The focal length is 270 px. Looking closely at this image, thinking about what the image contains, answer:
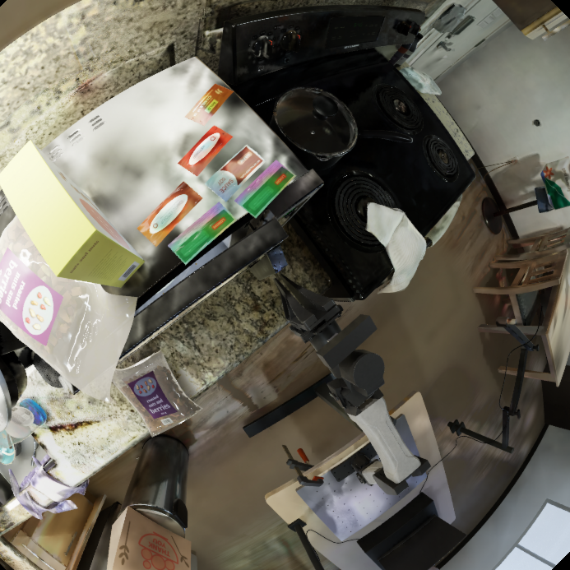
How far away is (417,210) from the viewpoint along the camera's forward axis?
0.723m

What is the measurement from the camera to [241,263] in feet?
1.128

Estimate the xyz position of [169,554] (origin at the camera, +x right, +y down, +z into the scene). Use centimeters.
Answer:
(-40.7, 96.7, 56.1)

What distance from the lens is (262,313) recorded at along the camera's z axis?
64.1 cm

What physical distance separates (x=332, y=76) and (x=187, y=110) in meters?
0.603

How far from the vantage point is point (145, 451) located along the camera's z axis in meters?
1.115

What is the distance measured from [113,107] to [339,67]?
26.75 inches

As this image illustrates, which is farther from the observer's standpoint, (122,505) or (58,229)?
(122,505)

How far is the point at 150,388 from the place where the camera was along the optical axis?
1.655 ft

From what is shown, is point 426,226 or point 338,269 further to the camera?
point 426,226

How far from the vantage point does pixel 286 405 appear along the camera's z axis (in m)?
1.443

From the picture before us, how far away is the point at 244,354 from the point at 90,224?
516 mm

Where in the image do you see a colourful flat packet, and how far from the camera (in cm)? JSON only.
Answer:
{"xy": [192, 234], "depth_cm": 32.7}

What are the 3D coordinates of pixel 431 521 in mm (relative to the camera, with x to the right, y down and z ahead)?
(682, 1085, 780)

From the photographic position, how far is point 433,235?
2.630ft

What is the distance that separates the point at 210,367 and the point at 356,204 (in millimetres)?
540

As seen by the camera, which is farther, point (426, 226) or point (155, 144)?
point (426, 226)

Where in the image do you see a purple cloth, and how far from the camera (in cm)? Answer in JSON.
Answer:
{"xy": [57, 491], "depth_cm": 43.1}

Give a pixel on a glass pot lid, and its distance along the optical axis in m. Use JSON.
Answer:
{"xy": [334, 123], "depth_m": 0.533}

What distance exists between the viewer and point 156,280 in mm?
314
